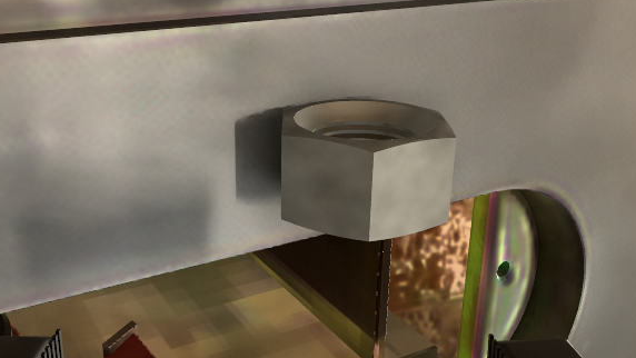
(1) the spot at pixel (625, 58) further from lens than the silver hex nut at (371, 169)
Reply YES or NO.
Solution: YES
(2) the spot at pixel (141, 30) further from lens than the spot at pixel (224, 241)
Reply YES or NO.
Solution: NO
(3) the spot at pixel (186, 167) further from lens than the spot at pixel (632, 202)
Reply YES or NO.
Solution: NO
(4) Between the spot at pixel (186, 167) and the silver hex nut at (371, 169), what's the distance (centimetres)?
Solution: 4.1
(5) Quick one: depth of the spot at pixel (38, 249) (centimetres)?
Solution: 13.2
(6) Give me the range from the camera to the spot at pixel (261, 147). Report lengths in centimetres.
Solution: 15.2
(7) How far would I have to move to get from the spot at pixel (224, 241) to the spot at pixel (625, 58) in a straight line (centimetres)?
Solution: 13.0
